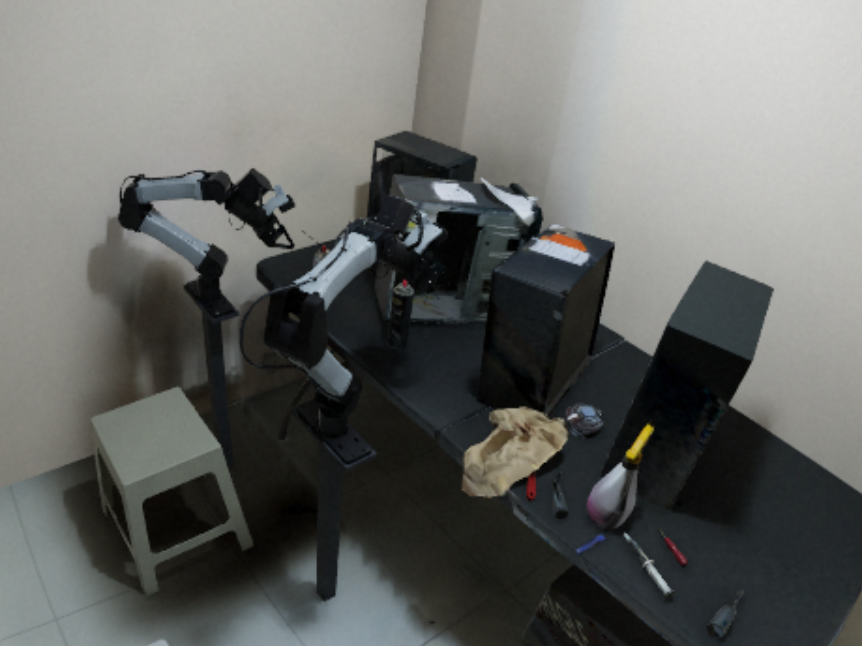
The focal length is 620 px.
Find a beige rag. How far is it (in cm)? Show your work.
Pixel: (535, 440)
Edges: (462, 479), (547, 415)
Span in the image = √((547 - 462)² + (479 - 415)²) = 106 px
True span ≈ 22.7 cm
Distance = focal length × true span / span in the image = 620 × 22.7 / 106 = 132.8 cm
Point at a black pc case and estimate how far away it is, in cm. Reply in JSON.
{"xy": [529, 336], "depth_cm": 127.3}
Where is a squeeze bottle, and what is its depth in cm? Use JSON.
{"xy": [608, 508], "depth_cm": 109.3}
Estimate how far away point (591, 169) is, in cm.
168.2
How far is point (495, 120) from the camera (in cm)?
190.5
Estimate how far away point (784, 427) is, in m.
1.401
